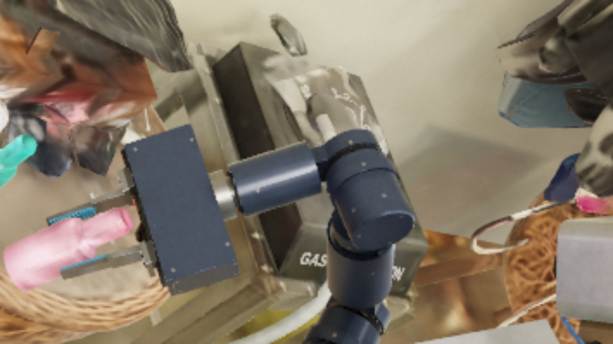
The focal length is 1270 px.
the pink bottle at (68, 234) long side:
0.1 m.
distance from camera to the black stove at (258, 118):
1.9 m.
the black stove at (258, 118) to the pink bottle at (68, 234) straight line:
0.7 m.
